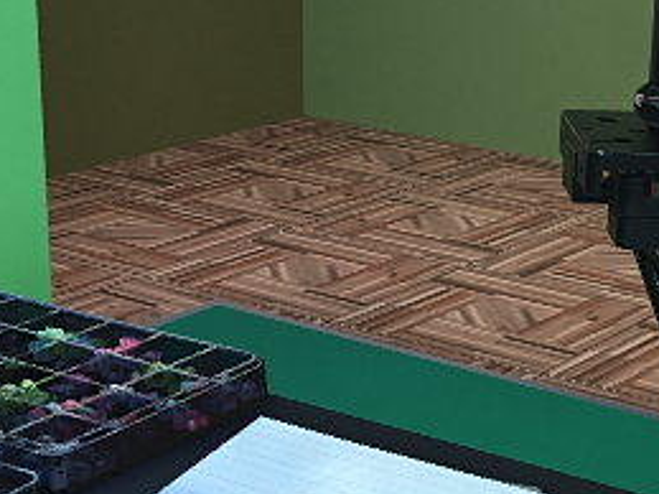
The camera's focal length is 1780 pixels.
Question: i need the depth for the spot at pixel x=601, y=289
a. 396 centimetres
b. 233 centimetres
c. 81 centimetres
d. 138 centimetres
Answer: b

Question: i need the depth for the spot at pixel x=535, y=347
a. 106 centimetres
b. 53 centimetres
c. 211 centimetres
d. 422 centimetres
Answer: c

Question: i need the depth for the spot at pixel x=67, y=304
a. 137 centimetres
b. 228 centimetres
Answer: b

